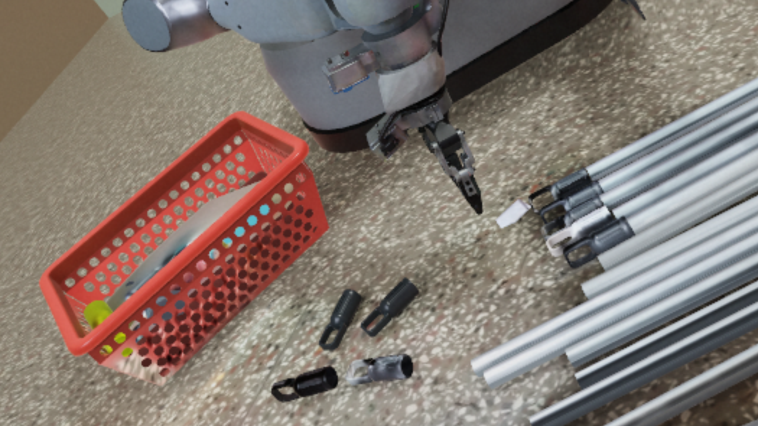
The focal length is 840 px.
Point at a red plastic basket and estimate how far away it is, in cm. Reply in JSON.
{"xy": [259, 130], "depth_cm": 132.6}
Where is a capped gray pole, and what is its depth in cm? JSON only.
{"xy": [628, 172], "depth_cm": 101.2}
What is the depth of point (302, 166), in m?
1.218
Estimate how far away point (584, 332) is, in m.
0.862
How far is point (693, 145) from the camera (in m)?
1.003
